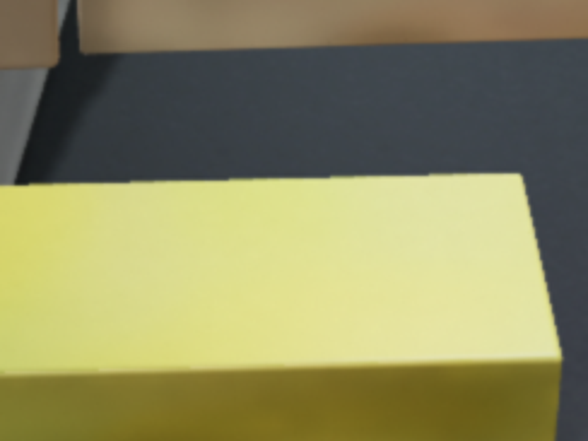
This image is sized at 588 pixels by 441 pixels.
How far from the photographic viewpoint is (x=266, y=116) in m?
1.10

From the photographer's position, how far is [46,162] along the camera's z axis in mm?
1074

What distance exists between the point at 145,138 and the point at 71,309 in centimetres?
17.7

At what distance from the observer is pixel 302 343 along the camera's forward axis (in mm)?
909

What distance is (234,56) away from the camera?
1.13 metres

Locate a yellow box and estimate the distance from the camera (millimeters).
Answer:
[61,386], 899 millimeters

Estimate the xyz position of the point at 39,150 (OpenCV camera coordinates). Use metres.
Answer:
(-0.086, -0.024, 1.080)

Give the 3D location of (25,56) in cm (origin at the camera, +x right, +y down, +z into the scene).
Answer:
(-4.9, -3.0, 58.8)

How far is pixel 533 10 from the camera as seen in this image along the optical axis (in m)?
0.58

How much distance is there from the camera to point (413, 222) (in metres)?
0.96

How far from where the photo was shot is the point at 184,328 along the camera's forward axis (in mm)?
913

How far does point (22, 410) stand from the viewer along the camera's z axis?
35.56 inches
